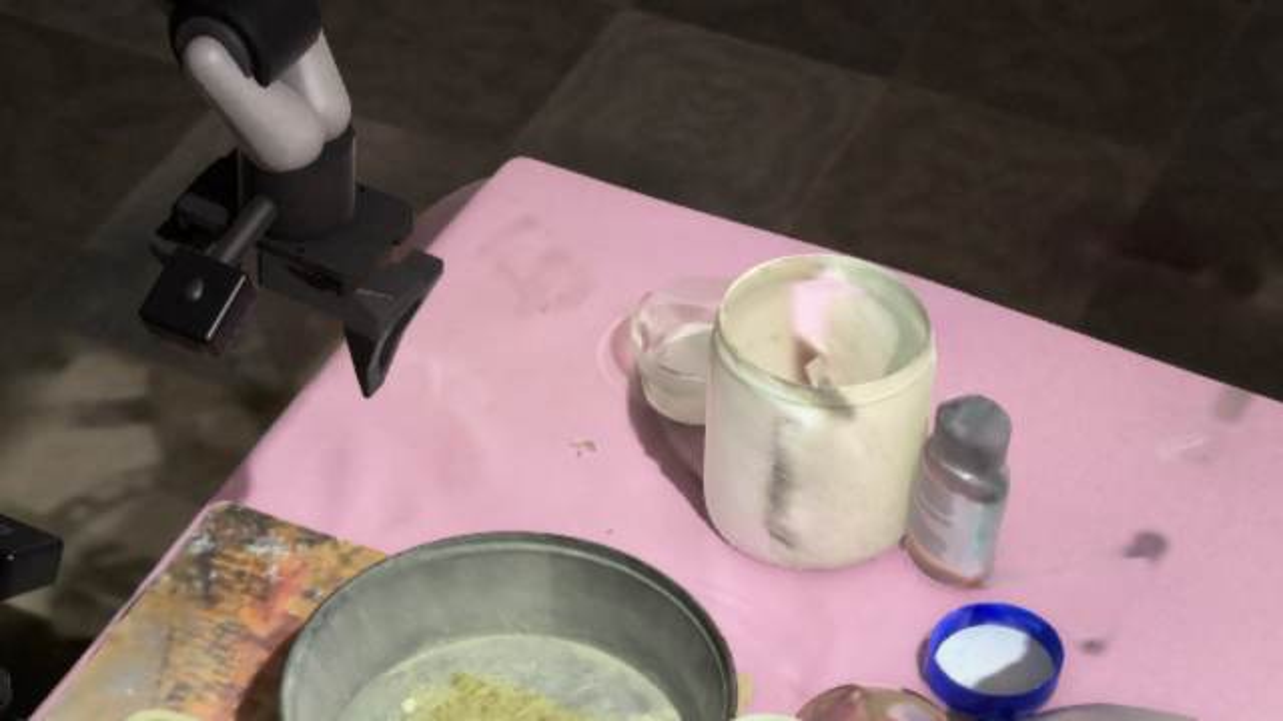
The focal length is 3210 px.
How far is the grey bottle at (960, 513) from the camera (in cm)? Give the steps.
Real size ≈ 5.4 cm
Edges: (910, 504), (1004, 521)
Size in the image = √((1004 − 910)² + (521 − 504)²) = 96 px
Distance from the camera = focal length × real size / size in the image = 3210 × 5.4 / 96 = 180.6 cm
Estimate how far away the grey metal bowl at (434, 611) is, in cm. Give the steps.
Real size ≈ 21.3 cm
Edges: (303, 625), (717, 625)
Size in the image = 717 − 303 = 414 px
Distance from the camera = focal length × real size / size in the image = 3210 × 21.3 / 414 = 165.2 cm
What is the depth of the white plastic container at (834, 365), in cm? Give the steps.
Real size ≈ 17.3 cm
Edges: (813, 568), (826, 254)
Size in the image = √((826 − 813)² + (568 − 254)²) = 314 px
Distance from the camera = focal length × real size / size in the image = 3210 × 17.3 / 314 = 176.9 cm
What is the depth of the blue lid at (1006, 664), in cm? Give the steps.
Real size ≈ 7.2 cm
Edges: (928, 645), (1060, 678)
Size in the image = √((1060 − 928)² + (678 − 645)²) = 136 px
Distance from the camera = focal length × real size / size in the image = 3210 × 7.2 / 136 = 169.9 cm
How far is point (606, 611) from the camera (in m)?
1.709
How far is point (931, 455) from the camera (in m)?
1.741
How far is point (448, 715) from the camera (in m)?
1.674
